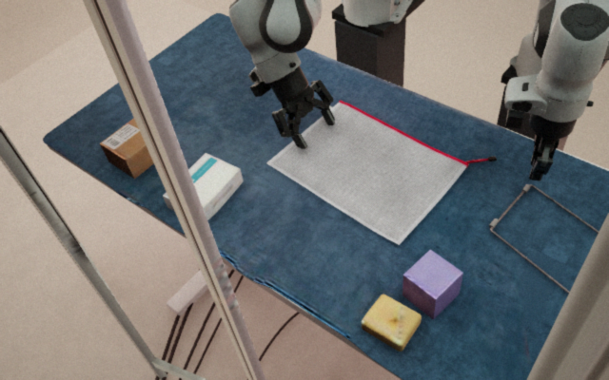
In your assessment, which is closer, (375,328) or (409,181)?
(375,328)

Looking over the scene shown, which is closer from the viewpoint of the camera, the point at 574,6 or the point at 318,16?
the point at 574,6

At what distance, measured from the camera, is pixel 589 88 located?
3.111 ft

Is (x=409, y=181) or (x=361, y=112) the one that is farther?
(x=361, y=112)

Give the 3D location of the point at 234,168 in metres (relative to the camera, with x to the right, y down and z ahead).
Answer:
(-0.146, -0.045, 1.232)

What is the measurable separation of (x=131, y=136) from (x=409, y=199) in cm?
61.7

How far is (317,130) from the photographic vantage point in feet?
4.369

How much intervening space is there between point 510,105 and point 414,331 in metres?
0.417

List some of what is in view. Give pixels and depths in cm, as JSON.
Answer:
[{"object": "white mesh zipper bag", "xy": [390, 182], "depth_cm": 121.2}, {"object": "purple block", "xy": [444, 281], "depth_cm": 97.9}, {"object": "yellow block", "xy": [386, 319], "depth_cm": 99.1}]

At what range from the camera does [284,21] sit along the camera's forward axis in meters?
1.060

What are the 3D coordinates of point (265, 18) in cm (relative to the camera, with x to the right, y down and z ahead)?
(-7.0, -31.2, 107.3)

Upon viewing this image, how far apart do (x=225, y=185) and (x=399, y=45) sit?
0.744m

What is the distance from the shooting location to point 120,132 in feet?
4.289

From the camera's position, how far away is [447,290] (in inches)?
38.47

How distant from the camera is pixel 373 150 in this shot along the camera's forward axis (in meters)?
1.276

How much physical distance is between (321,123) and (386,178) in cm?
22.0

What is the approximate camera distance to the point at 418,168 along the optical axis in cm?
123.0

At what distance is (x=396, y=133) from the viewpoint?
1.300 meters
